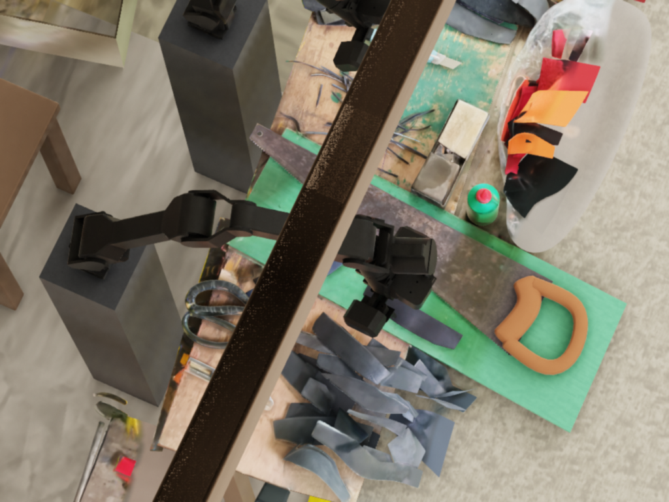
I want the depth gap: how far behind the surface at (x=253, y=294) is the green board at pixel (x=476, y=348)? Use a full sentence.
Seen from the camera, the green board at pixel (x=476, y=348) lies further off than the surface at (x=253, y=294) by about 1.71 metres.

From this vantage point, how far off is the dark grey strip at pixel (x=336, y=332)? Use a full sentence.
Along the camera's viewing axis, the dark grey strip at pixel (x=336, y=332) is 4.35 metres out.

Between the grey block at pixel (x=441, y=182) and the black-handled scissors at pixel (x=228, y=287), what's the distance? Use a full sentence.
The distance of the grey block at pixel (x=441, y=182) from the black-handled scissors at pixel (x=228, y=287) is about 0.39 metres.

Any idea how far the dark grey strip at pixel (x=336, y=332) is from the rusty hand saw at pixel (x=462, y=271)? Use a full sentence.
The rusty hand saw at pixel (x=462, y=271) lies at a distance from the dark grey strip at pixel (x=336, y=332) of about 0.23 metres.

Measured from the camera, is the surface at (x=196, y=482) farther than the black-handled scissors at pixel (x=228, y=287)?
No.

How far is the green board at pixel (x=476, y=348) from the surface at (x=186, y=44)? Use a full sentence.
The green board at pixel (x=476, y=348) and the surface at (x=186, y=44) sit about 0.72 metres from each other.

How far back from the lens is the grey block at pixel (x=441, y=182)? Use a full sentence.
Along the camera's viewing axis, the grey block at pixel (x=441, y=182) is 4.42 metres out.

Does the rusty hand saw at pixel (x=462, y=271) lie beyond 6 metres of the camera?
No.

